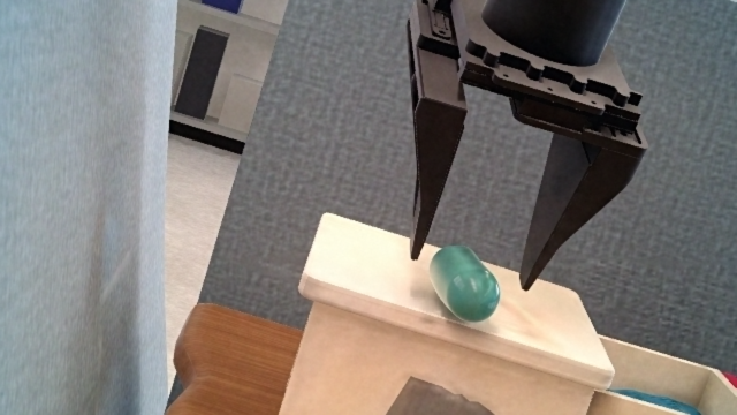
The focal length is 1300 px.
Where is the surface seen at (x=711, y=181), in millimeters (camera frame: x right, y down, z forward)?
(223, -17, 843)

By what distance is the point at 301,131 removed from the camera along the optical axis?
83.3 centimetres

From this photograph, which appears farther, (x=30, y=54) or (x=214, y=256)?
(x=214, y=256)

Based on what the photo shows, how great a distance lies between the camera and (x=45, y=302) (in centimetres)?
49.4

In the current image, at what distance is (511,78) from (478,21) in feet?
0.140

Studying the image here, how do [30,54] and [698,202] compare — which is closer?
[30,54]

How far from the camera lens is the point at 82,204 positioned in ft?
1.865

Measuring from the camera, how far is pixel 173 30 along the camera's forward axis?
94.1cm

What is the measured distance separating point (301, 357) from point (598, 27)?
197 millimetres

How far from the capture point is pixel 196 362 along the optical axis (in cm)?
73.0

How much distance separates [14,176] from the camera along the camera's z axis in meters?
0.419

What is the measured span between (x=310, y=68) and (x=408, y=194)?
10.3 centimetres

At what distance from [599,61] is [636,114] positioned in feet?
0.118

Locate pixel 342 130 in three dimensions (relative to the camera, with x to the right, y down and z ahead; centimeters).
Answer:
(-1.7, -4.9, 83.3)

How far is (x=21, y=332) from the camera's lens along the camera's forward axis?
450 mm

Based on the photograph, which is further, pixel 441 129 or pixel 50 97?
pixel 441 129

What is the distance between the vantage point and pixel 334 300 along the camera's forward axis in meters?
0.574
